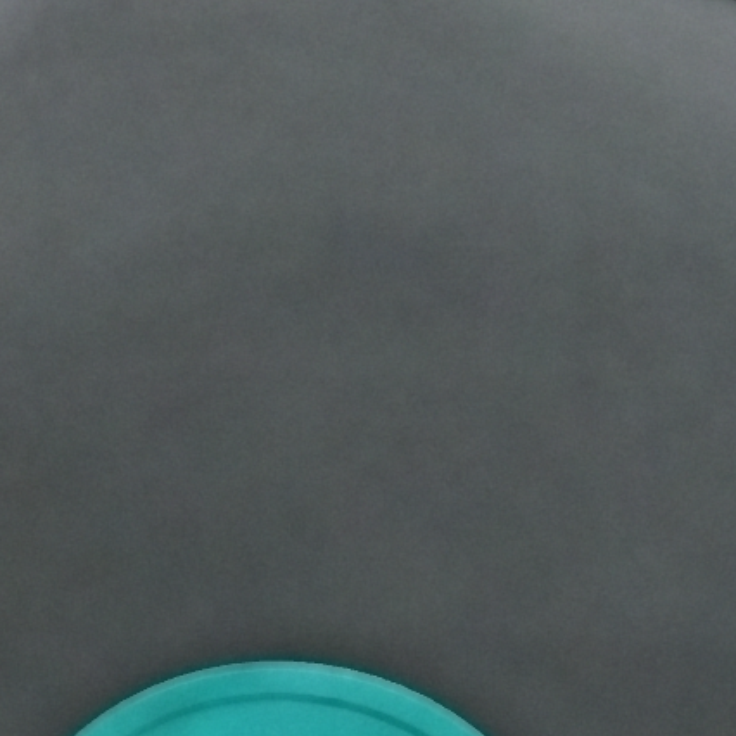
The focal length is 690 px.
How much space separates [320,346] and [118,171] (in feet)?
0.22

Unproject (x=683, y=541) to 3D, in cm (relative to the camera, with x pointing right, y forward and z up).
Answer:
(5.5, 10.7, -2.8)

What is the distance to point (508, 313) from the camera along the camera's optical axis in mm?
130

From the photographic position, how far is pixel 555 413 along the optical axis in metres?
0.12

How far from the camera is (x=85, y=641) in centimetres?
9.1

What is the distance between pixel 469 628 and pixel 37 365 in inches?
3.48

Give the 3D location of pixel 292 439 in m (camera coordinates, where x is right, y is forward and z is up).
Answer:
(-0.012, 0.112, -0.012)

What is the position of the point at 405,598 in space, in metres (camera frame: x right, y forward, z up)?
(0.006, 0.099, -0.034)

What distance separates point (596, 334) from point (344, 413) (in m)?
0.05

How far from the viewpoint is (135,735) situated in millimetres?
69

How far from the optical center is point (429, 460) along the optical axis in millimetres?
112

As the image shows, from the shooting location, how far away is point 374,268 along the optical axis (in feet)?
0.44

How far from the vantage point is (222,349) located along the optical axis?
12.0 centimetres

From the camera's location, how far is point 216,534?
0.335 ft

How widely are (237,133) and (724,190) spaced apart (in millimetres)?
122

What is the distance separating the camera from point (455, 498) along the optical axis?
10.8cm

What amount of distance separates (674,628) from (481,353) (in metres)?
0.06
